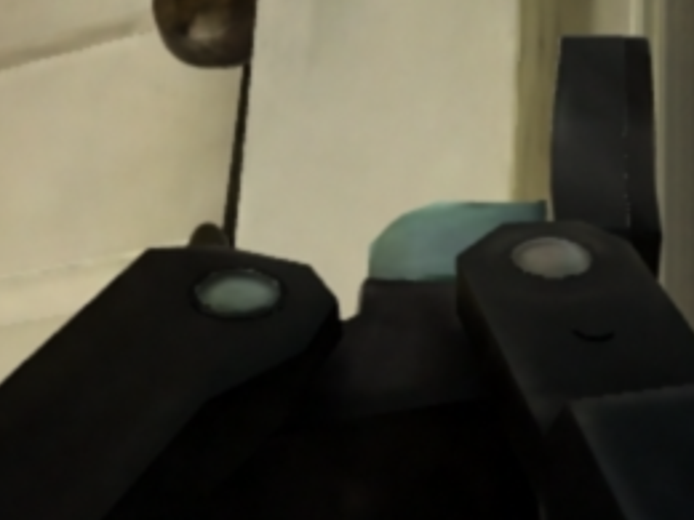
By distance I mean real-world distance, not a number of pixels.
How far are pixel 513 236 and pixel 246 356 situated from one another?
0.070 ft

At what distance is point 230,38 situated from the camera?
2.264ft

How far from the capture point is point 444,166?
52.7 centimetres

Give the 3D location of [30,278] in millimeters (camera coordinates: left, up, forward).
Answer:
(120, -7, 788)

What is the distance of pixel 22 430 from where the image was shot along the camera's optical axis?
0.106m

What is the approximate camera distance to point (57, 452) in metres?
0.104

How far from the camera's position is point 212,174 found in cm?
75.0

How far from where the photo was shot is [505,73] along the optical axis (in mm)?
527

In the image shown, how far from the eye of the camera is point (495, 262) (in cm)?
12.2

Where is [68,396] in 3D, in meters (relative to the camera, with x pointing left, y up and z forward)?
(0.015, -0.007, 0.109)

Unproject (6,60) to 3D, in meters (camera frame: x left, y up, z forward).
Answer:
(0.137, 0.081, 0.841)

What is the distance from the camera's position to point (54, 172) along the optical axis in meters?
0.796

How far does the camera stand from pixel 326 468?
4.60 inches
